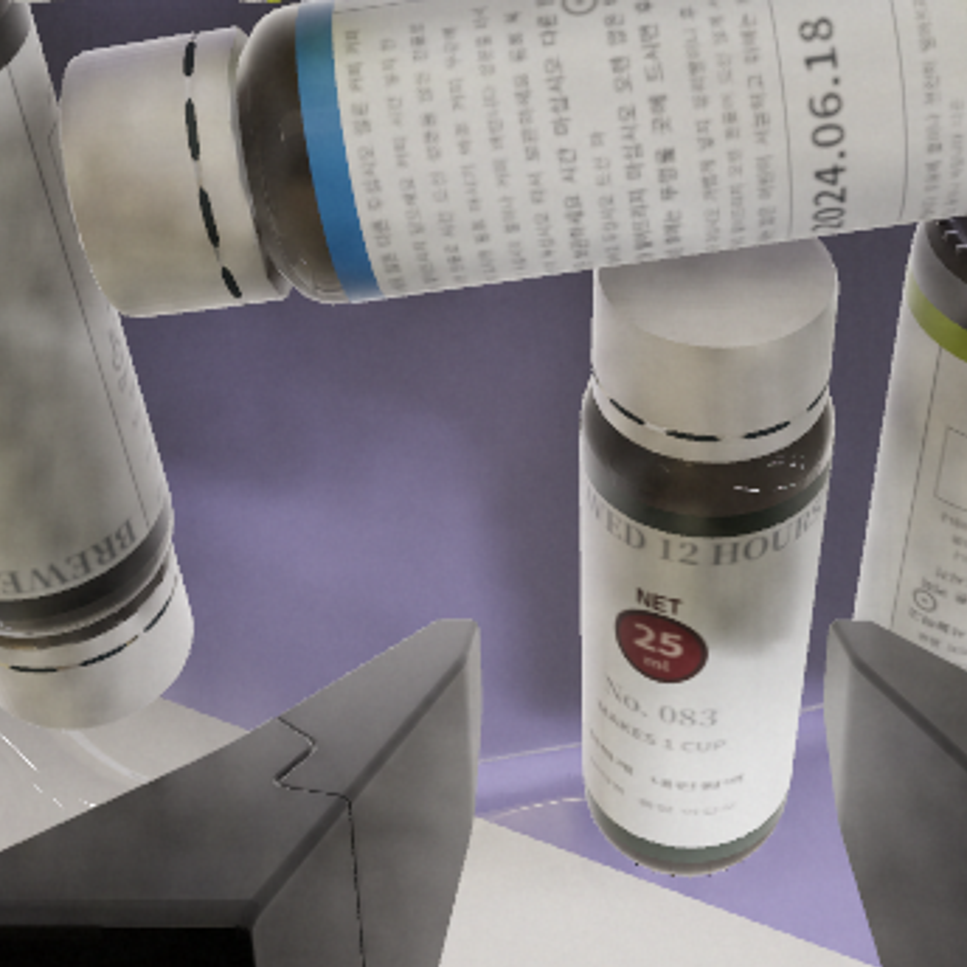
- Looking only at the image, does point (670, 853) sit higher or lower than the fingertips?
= Lower.
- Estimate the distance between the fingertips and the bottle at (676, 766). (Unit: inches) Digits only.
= 0.9
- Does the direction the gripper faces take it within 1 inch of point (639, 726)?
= Yes.
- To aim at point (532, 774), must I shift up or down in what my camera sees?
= down
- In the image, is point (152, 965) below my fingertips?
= Yes.
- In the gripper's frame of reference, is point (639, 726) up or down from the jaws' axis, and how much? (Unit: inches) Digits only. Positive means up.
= -0.6
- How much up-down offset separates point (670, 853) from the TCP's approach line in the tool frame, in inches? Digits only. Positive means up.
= -1.4
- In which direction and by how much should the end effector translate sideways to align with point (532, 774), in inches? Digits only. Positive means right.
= -0.5
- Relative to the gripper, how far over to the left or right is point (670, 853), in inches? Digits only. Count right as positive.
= +0.1
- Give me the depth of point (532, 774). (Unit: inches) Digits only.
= 9.1
